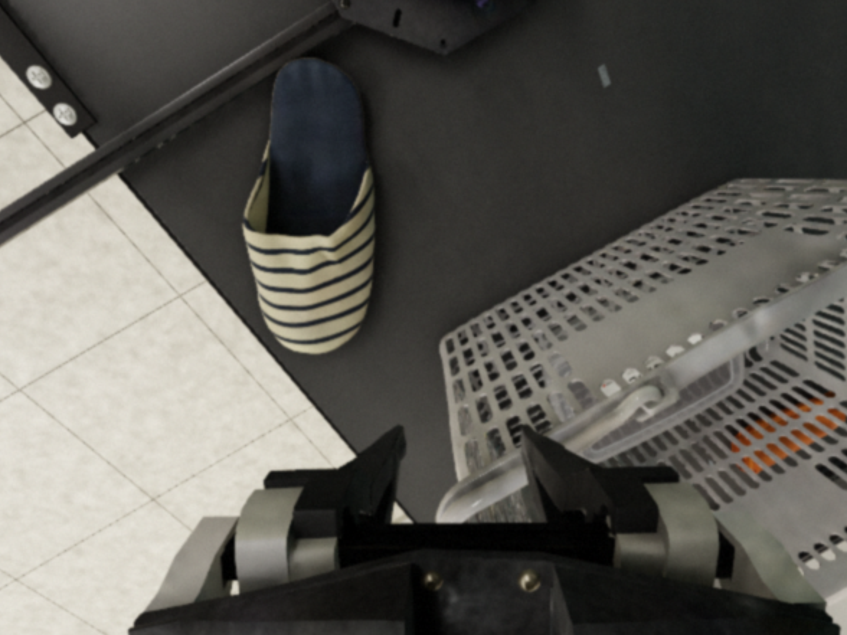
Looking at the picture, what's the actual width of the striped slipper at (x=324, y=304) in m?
0.105
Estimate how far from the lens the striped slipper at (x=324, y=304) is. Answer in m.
0.428
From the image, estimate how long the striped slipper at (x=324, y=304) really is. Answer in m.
0.250
